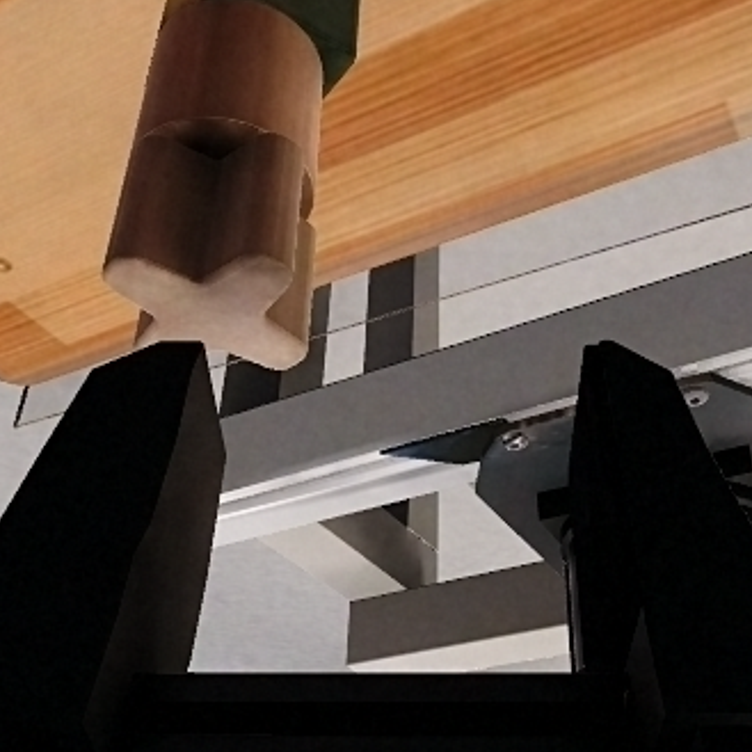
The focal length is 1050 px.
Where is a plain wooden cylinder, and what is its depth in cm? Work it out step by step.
Position in the image: (257, 58)
Edge pixels: (153, 55), (319, 126)
Apparent size = sqrt((319 - 153)**2 + (126 - 55)**2) = 181 px
Real size ~ 2.8 cm
Depth = focal length * real size / apparent size = 1050 * 2.8 / 181 = 16.2 cm
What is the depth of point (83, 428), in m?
0.11
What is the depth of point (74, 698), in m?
0.09
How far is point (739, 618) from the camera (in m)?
0.09
